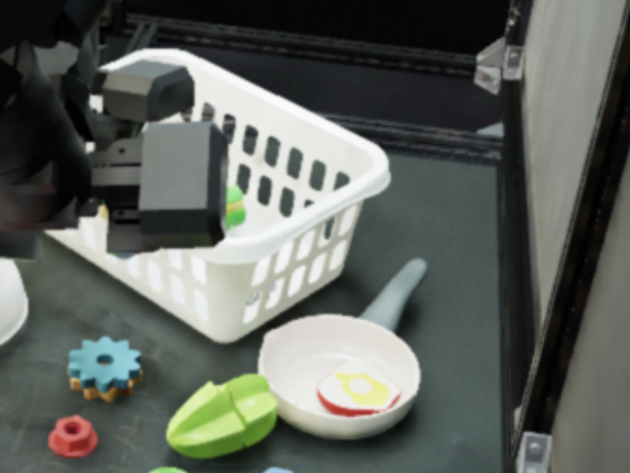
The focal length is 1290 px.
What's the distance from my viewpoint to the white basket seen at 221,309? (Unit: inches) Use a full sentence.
Along the camera's viewing axis, the white basket seen at 221,309 is 37.4 in out.
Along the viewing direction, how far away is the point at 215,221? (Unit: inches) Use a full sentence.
Relative to the camera, the point at 215,221 sits at a depth of 24.6 in.
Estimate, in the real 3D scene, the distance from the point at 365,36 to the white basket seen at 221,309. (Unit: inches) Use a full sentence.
Between the point at 365,36 and the white basket seen at 221,309, the distance is 21.5 in.
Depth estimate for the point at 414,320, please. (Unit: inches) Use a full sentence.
The point at 414,320 has a depth from the camera of 40.6 in.
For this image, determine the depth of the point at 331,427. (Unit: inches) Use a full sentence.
The point at 331,427 sits 34.9 in from the camera.
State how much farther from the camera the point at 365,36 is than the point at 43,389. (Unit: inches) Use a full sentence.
The range offset of the point at 365,36 beyond the point at 43,389 is 19.2 in.
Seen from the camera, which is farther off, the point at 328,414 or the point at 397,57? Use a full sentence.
Between the point at 328,414 and the point at 397,57, the one lying at greater depth is the point at 397,57.
